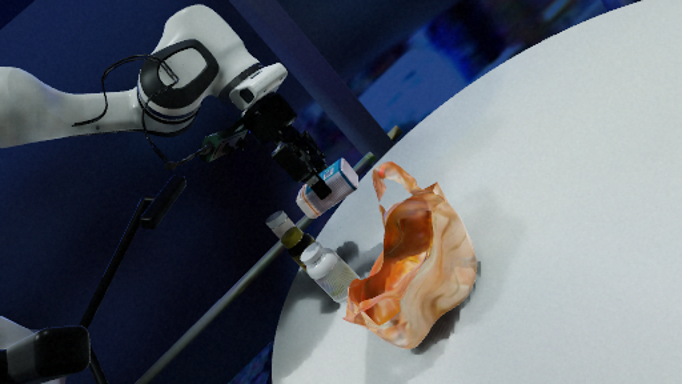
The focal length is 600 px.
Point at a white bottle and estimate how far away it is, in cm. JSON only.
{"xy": [337, 276], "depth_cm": 95.1}
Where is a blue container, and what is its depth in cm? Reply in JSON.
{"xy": [336, 174], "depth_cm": 92.0}
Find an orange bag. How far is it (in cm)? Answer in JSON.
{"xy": [402, 288], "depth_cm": 70.7}
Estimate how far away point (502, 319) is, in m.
0.701
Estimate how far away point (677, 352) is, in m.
0.527
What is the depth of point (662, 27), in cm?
94.0
